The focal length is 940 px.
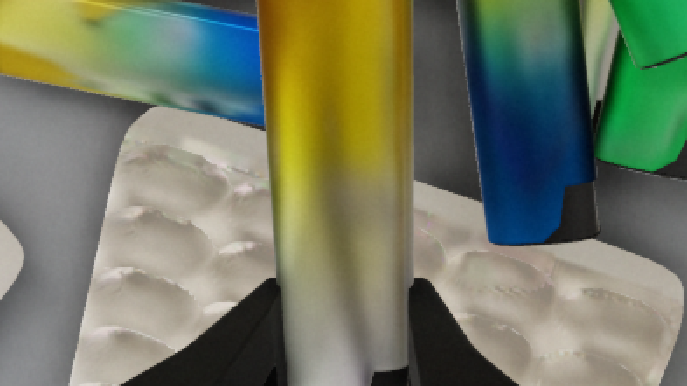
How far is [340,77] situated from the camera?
0.413ft

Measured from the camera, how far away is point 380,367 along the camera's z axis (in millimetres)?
147

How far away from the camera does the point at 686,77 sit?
152mm

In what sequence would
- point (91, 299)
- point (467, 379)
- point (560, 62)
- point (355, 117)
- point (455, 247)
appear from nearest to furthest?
point (467, 379)
point (355, 117)
point (560, 62)
point (455, 247)
point (91, 299)

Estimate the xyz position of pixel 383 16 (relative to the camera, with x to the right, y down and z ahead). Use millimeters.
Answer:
(5, -23, 122)

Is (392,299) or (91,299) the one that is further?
(91,299)

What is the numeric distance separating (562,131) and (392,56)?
0.155ft

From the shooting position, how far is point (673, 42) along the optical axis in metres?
0.141

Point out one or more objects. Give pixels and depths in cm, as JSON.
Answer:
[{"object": "blue-yellow lighter", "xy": [520, 142], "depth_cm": 16.2}]

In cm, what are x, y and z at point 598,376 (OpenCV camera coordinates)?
(5.2, 3.7, 19.0)

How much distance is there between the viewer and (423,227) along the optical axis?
0.591ft

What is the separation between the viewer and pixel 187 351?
0.117 m

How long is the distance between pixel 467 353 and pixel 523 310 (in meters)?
0.075

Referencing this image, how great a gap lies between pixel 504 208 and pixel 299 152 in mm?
49

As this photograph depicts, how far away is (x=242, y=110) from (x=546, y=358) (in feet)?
0.258

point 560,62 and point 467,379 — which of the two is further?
point 560,62

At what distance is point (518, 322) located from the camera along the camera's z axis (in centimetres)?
18.3

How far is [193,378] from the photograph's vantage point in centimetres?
10.9
